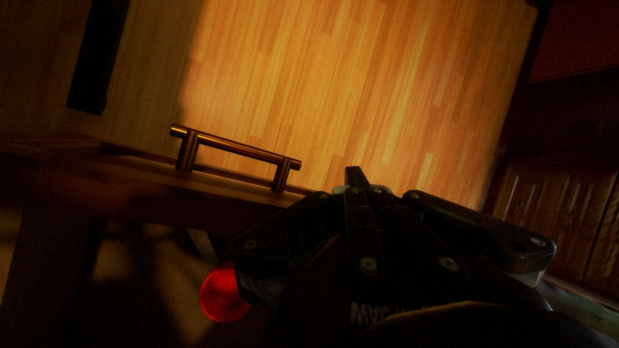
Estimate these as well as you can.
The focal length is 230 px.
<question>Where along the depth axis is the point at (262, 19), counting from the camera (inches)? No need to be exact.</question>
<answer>~36in</answer>
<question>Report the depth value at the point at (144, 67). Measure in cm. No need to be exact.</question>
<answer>~79cm</answer>
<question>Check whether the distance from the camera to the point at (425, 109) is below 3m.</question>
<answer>yes</answer>
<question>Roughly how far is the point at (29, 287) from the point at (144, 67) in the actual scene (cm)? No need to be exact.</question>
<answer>~88cm</answer>
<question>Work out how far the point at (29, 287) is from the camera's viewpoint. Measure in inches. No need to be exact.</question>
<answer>~6in</answer>
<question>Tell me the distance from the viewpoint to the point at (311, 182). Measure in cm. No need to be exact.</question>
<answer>~108cm</answer>
